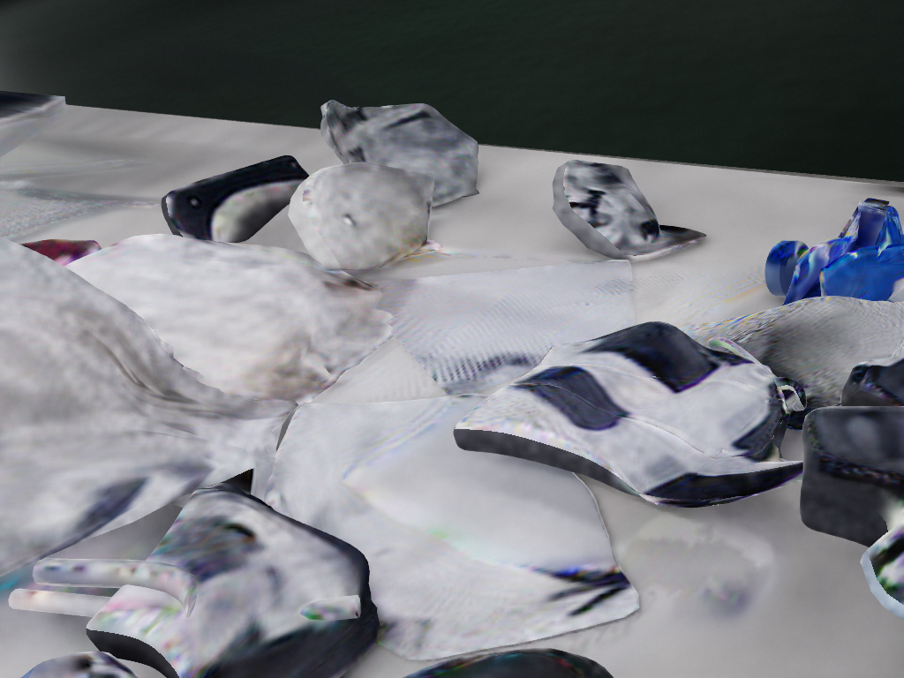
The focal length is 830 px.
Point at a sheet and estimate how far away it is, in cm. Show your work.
Location: (513, 316)
Opposite edges: (398, 340), (634, 318)
Apparent span = √((634 - 398)² + (340 - 318)²) = 237 px
Physical span ≈ 34.4 cm
Distance = focal length · physical span / apparent span = 830 · 34.4 / 237 = 120.5 cm
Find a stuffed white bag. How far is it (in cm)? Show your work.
Location: (343, 229)
Opposite edges: (292, 223), (431, 207)
Apparent span = √((431 - 292)² + (223 - 207)²) = 140 px
Physical span ≈ 24.8 cm
Distance = focal length · physical span / apparent span = 830 · 24.8 / 140 = 147.0 cm
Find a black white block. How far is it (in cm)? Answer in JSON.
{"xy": [215, 216], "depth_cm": 152.1}
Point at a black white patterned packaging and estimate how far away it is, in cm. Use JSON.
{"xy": [667, 401], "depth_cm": 88.5}
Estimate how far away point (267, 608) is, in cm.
74.8
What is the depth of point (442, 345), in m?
1.199
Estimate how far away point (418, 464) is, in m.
0.986
